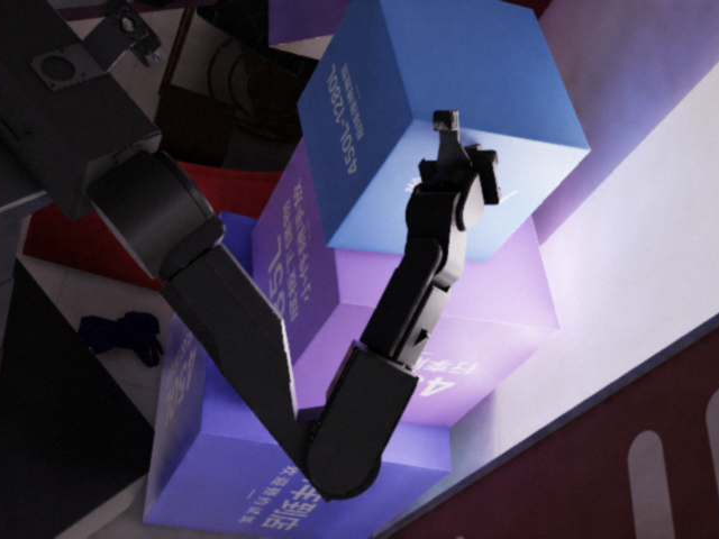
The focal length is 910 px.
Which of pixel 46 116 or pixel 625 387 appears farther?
pixel 625 387

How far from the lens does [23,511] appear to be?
5.396ft

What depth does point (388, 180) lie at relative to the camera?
4.200 ft

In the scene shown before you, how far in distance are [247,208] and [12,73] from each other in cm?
116.3

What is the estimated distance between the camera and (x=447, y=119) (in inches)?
44.20

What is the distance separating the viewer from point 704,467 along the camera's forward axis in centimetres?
104.8

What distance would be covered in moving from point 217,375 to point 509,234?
0.596 m

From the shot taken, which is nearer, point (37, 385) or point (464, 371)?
point (464, 371)

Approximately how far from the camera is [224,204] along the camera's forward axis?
7.181ft

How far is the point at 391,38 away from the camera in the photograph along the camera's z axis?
1.256 meters

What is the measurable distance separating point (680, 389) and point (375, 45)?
0.624m

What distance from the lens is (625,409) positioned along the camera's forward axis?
1214 mm

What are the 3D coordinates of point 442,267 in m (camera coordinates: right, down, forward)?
(0.098, -0.002, 1.075)

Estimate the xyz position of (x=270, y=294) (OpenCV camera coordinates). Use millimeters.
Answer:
(-166, 47, 1690)

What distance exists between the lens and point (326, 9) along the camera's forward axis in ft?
7.012

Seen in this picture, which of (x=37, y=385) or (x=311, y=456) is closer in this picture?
(x=311, y=456)

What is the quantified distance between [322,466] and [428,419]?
2.403 ft
